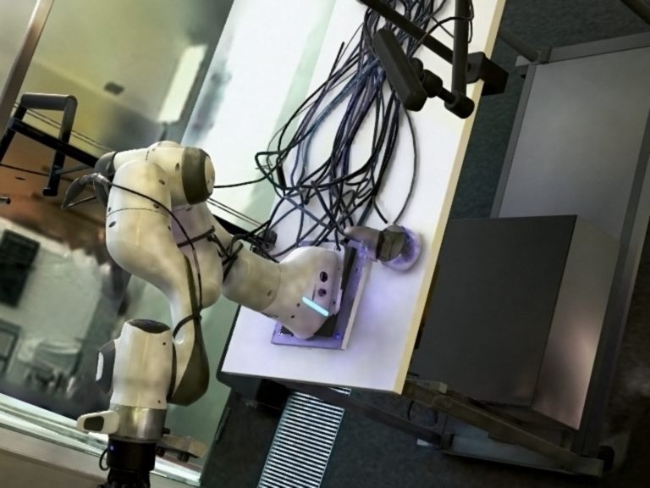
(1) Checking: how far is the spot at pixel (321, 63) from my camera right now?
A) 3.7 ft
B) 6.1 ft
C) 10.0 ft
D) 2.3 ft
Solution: C)
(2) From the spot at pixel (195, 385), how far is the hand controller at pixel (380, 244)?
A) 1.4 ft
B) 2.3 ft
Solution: B)
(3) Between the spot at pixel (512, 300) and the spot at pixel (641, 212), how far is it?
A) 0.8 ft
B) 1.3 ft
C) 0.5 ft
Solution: B)
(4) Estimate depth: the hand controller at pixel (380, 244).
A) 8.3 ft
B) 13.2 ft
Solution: A)
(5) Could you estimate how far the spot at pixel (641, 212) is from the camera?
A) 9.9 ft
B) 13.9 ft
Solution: A)
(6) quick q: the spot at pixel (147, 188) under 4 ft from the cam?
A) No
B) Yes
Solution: A)
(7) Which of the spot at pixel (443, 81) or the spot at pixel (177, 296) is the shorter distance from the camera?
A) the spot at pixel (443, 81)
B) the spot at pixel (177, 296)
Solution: B)
